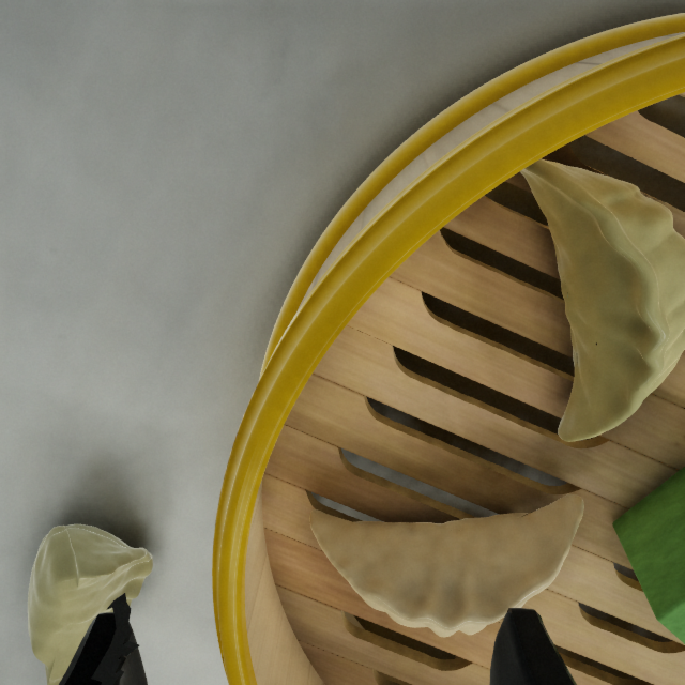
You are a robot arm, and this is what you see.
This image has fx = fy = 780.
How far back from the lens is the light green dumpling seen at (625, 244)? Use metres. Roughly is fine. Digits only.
0.13
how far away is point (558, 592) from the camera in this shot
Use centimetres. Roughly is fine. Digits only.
19
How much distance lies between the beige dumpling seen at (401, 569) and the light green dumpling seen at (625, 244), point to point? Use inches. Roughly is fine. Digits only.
3
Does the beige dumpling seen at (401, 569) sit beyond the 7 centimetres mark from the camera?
yes
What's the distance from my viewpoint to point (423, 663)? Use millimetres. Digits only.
198
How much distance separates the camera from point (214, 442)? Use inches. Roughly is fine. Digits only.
8
